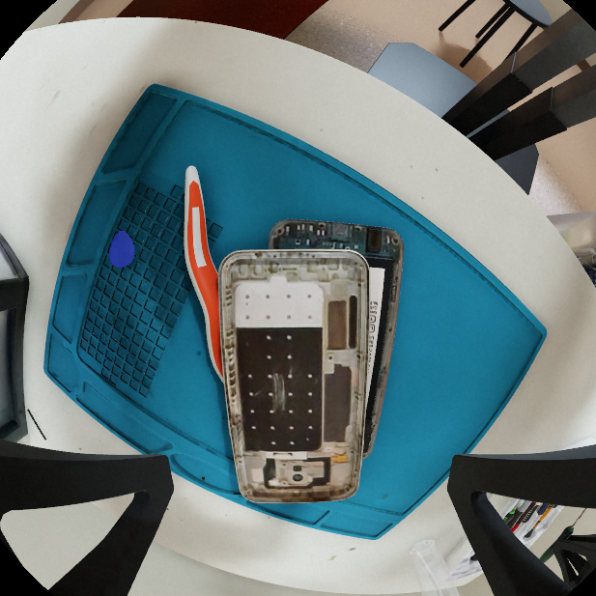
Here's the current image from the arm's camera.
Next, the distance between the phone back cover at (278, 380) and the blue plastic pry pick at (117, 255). roughly 11.6cm
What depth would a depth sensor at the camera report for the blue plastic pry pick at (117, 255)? roughly 13.3cm
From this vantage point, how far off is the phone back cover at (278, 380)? roughly 13.0cm
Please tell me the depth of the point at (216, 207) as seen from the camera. roughly 13.0cm
